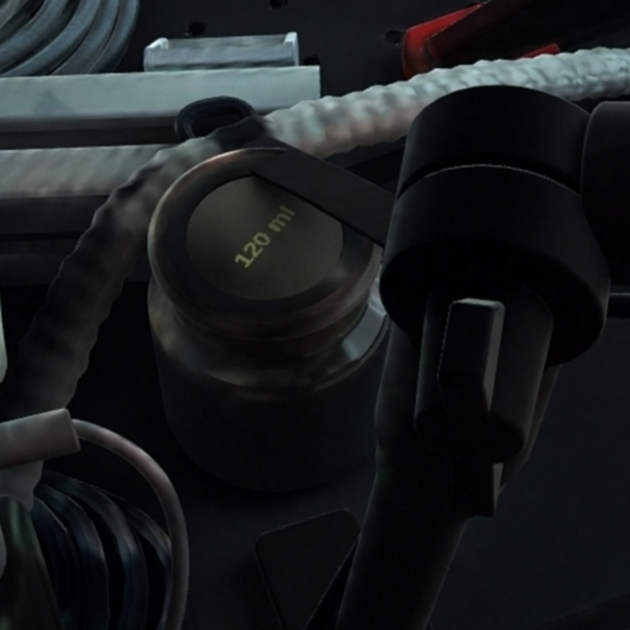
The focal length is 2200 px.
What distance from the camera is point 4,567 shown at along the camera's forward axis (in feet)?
1.55

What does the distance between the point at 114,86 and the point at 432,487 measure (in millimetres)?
231

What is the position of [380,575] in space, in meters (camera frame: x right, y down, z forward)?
(0.013, 0.050, 0.427)

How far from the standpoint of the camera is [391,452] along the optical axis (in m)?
0.37

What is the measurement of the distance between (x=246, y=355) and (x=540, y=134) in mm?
209

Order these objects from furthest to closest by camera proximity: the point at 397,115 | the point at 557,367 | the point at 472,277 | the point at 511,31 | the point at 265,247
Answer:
the point at 511,31 > the point at 397,115 > the point at 265,247 > the point at 557,367 > the point at 472,277

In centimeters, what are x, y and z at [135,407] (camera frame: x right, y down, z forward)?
(-4.7, 2.4, 57.8)

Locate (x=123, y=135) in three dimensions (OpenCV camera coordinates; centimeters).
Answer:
(-5.0, -4.7, 57.3)

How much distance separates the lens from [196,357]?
52.3 centimetres

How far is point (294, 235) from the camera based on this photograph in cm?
51.6

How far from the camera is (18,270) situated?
57.7 centimetres

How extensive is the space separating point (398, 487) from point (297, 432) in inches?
6.13

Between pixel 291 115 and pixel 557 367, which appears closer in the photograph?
pixel 557 367

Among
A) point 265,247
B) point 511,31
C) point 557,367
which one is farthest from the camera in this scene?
point 511,31

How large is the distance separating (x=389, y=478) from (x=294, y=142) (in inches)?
7.01

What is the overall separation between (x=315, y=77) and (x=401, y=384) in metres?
0.24

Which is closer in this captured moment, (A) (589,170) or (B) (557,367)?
(A) (589,170)

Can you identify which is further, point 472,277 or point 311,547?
point 311,547

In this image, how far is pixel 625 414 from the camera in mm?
572

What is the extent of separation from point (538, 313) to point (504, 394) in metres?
0.01

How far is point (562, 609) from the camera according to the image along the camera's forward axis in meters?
0.54

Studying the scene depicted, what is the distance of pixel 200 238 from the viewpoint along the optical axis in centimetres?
51.6

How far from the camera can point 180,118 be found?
55.5cm
